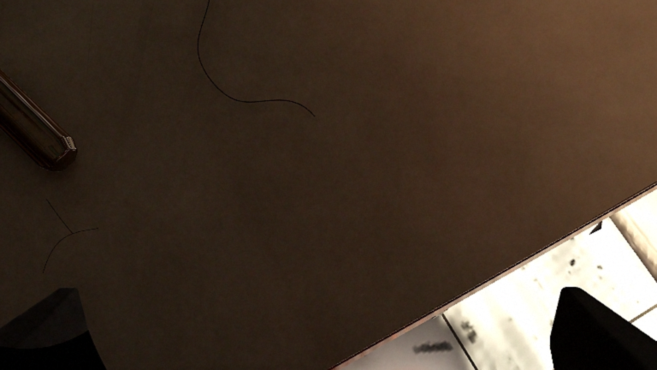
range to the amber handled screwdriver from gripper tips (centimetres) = 12.0
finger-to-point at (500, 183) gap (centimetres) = 11.6
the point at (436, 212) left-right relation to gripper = right
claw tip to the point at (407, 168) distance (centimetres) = 10.5
